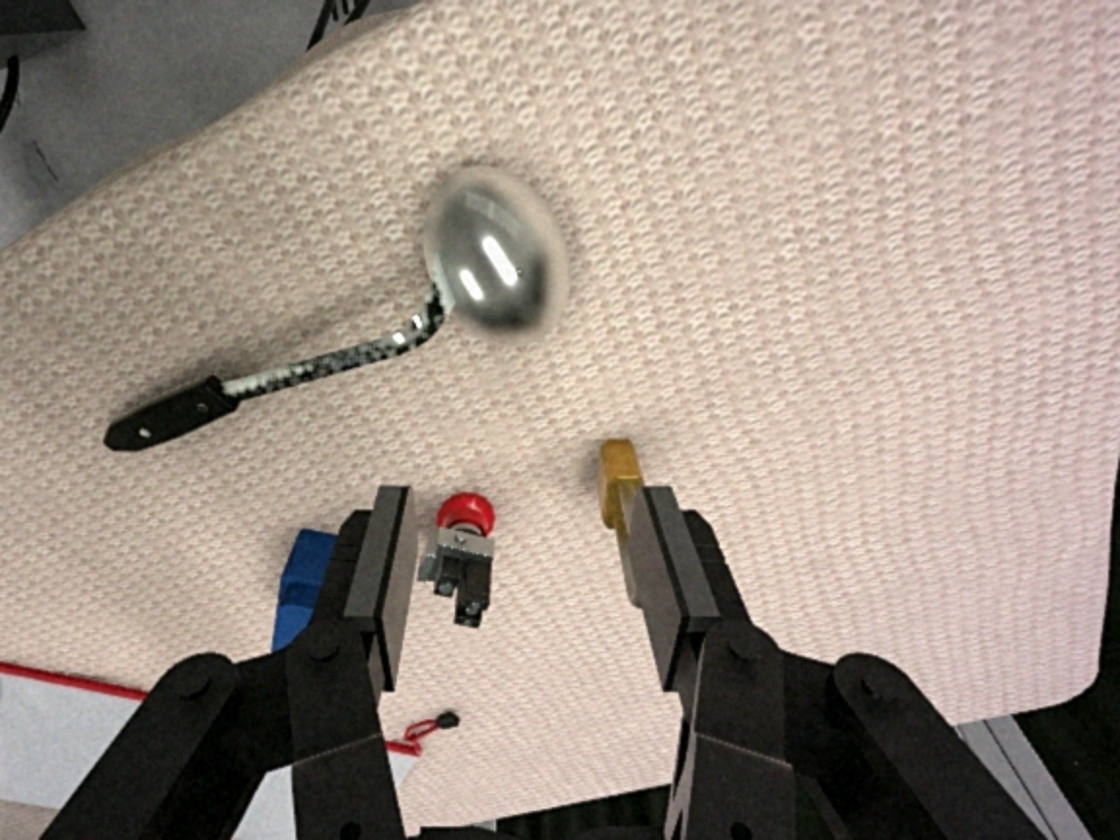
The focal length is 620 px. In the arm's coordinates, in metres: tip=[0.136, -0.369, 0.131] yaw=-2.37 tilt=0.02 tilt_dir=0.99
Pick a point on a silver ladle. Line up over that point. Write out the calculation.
Silver ladle: pixel (506, 302)
Spot straight below the gripper: (520, 295)
Offset right in the image ≈ -0.005 m
Offset up in the image ≈ -0.002 m
Image right, in the arm's axes = (cos(yaw), sin(yaw)) = (cos(-2.37), sin(-2.37)) = (-0.717, -0.697)
Image up, in the arm's axes = (-sin(yaw), cos(yaw)) = (0.697, -0.717)
Move = offset right * image right + offset up * image up = -0.005 * (-0.717, -0.697) + (-0.002) * (0.697, -0.717) = (0.002, 0.005) m
New position = tip + move = (0.136, -0.369) + (0.002, 0.005) = (0.138, -0.364) m
Distance to move = sqrt(0.002^2 + 0.005^2) = 0.005 m
Lined up to begin with (within 0.02 m)? 0.005 < 0.02, so yes
